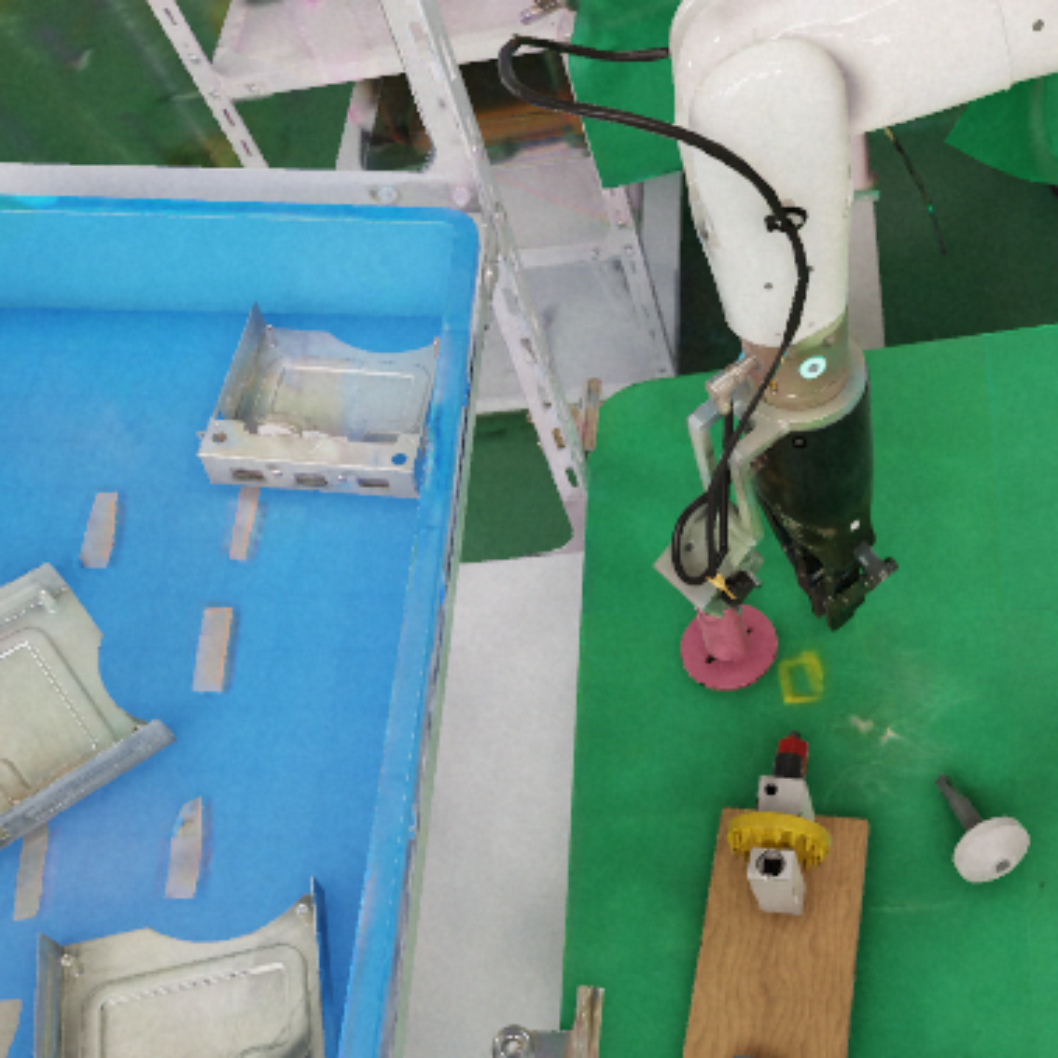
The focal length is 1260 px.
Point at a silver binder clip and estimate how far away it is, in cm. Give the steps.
Location: (549, 1056)
Opposite edges: (492, 1043), (598, 1052)
Span in the image = √((598 - 492)² + (1052 - 1043)²) = 106 px
Real span ≈ 6.5 cm
Depth = focal length · real span / span in the image = 1260 · 6.5 / 106 = 77.3 cm
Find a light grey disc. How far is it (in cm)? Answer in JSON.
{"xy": [995, 852], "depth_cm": 76.1}
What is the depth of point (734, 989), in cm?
76.9
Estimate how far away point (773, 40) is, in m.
0.480
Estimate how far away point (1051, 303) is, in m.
2.137
